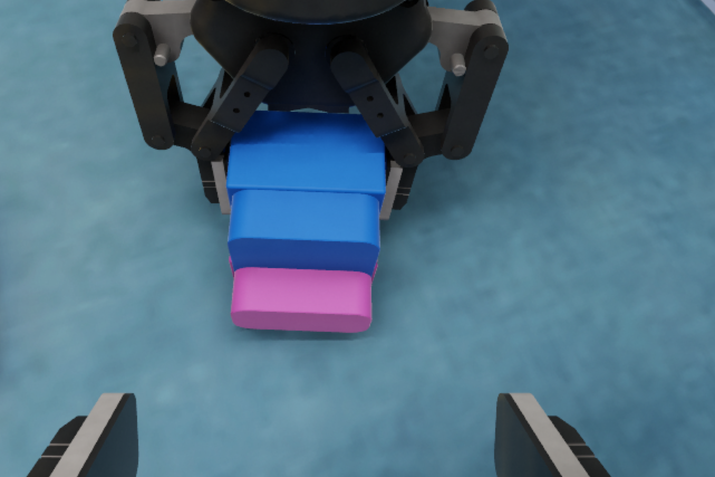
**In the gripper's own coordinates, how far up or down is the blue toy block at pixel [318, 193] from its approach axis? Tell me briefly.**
The gripper should go 1.4 inches up.

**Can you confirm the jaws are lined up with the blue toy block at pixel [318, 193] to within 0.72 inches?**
Nope.

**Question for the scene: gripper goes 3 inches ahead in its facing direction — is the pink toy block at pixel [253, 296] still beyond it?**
Yep.

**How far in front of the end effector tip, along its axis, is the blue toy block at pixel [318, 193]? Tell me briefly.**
It's 3.7 inches.

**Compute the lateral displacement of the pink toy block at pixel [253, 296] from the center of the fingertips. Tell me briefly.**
Maybe 0.9 inches to the left.

